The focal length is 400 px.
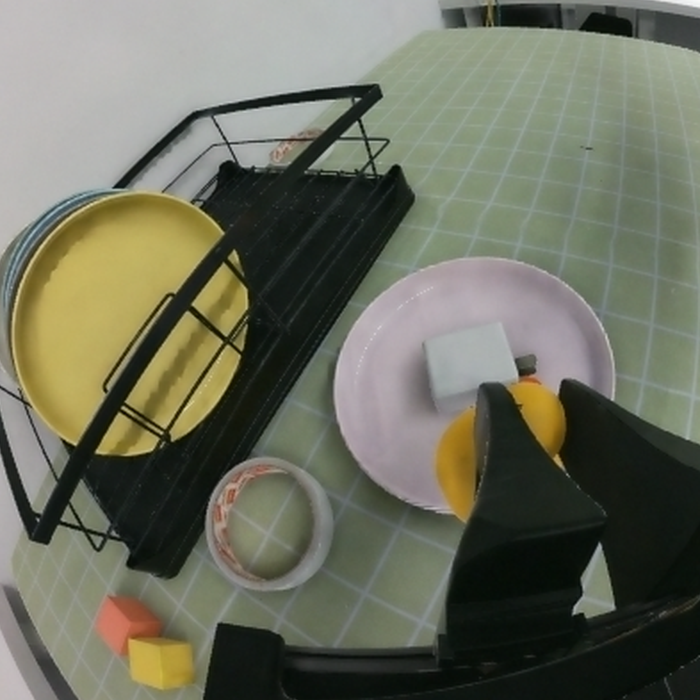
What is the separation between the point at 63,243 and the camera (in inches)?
7.85

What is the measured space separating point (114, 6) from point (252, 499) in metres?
0.533

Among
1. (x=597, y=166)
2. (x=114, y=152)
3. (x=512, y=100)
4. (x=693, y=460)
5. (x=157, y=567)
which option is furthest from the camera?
(x=512, y=100)

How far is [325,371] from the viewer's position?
0.307 meters

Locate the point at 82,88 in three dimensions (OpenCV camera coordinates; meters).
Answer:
(-0.306, -0.279, 0.309)

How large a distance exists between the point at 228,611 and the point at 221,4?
0.666 meters

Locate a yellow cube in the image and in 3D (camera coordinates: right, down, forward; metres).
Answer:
[166, 661], at (-0.132, 0.214, 0.199)

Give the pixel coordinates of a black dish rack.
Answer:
(321,237)

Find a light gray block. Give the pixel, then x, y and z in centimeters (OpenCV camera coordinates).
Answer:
[456,358], at (6.5, 0.6, 23.7)

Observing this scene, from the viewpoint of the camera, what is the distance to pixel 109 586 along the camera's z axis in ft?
0.896

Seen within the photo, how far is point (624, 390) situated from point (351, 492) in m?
0.191

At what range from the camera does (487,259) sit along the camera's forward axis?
27.9 cm

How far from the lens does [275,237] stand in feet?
1.312

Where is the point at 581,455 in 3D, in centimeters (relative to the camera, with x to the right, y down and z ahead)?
(6.6, 3.1, 9.9)

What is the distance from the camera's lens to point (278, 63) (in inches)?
19.61

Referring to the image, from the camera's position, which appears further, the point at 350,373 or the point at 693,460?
the point at 350,373

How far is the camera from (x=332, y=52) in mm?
565

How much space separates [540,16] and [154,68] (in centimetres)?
94.2

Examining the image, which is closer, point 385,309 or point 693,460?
point 693,460

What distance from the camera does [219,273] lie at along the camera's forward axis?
0.991 feet
